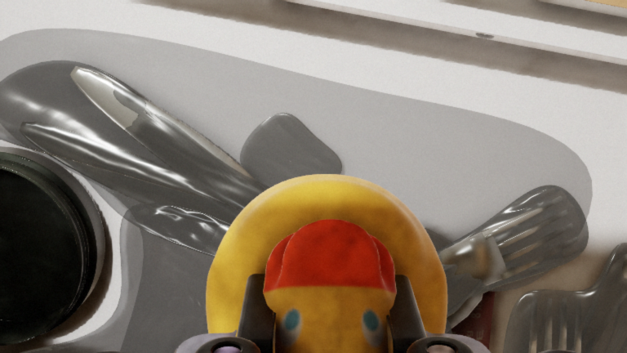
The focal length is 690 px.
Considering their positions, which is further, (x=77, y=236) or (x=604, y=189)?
(x=604, y=189)

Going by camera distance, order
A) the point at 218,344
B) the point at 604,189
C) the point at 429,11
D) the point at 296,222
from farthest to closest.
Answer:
the point at 604,189 > the point at 429,11 > the point at 296,222 > the point at 218,344

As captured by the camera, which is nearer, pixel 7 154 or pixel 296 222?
pixel 296 222

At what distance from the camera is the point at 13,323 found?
0.351 metres

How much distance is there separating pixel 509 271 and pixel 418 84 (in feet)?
0.336

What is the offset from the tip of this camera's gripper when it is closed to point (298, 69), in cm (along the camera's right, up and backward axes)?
(-1.1, 8.4, -16.7)

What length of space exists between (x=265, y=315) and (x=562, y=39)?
0.643 ft

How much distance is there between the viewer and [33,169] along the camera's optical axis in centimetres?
32.4

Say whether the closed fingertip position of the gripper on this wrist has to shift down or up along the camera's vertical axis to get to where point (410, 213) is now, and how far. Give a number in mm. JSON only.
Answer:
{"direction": "up", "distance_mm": 23}

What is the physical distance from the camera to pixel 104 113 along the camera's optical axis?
328mm

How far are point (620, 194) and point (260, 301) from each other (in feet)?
0.853

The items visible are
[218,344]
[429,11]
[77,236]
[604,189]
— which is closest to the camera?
[218,344]

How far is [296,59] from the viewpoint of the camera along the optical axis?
0.330 meters

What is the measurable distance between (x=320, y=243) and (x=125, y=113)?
21.7 cm

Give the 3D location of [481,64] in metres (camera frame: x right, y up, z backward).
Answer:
(0.081, 0.054, -0.331)

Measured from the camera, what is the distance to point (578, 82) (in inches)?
13.10

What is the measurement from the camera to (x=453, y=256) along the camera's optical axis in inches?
13.26

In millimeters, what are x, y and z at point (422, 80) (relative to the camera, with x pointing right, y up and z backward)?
(53, 46, -333)

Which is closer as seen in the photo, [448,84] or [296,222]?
[296,222]

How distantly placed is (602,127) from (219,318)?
241 millimetres

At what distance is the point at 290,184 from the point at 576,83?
8.34 inches

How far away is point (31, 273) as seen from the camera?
0.349 meters

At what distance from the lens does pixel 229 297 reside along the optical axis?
17.1 cm

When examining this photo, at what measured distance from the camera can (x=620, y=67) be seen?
1.087 ft

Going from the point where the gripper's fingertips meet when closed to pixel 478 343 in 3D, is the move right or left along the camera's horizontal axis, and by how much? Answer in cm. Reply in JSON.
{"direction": "right", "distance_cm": 2.8}

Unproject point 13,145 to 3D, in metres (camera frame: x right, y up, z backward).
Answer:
(-0.148, 0.015, -0.339)

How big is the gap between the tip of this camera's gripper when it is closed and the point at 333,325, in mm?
32
